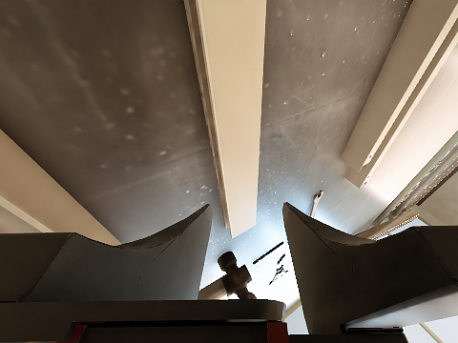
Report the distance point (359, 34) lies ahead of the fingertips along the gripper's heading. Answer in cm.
12.6

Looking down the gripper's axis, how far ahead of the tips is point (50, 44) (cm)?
1.0

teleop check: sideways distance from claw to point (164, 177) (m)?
left 0.066

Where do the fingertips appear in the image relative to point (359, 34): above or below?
Below

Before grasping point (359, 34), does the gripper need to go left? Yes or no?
No

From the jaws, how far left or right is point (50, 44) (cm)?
left 8.2

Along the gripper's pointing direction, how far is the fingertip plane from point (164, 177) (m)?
0.020

